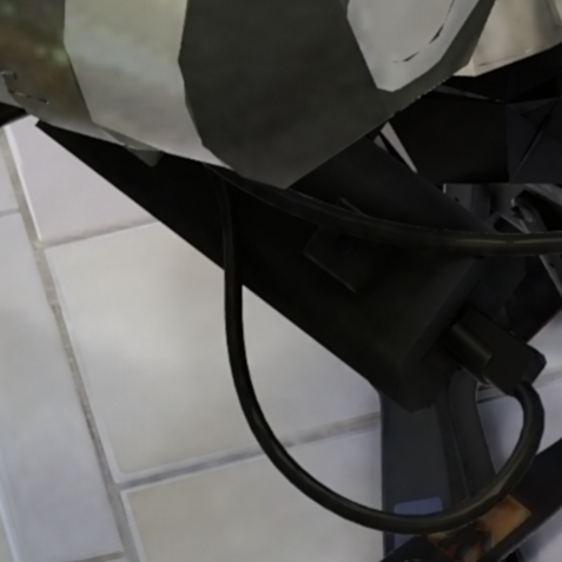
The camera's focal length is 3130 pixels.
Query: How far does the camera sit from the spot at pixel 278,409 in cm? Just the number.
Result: 95.2
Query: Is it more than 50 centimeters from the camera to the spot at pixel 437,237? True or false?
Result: True
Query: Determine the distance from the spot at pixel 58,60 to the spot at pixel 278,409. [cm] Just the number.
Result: 35.6
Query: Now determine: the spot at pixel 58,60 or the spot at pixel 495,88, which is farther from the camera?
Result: spot at pixel 495,88
